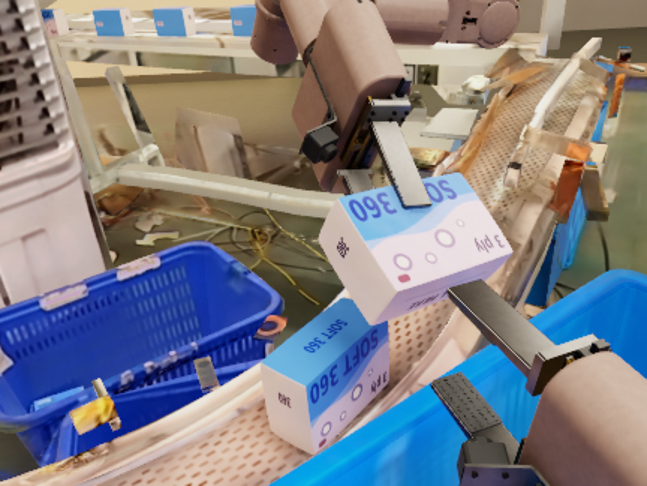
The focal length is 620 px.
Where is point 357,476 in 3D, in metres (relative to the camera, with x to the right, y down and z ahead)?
(0.024, 0.176, 0.454)

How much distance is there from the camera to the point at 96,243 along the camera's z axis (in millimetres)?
1932

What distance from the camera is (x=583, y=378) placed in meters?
0.295

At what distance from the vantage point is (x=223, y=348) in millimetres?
1506

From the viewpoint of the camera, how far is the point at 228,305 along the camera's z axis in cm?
183.3

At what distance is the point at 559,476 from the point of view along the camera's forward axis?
0.306 meters

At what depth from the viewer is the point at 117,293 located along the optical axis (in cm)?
178.6

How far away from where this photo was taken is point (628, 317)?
2.149 ft

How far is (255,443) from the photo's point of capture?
1.898ft

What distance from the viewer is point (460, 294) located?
0.388 metres
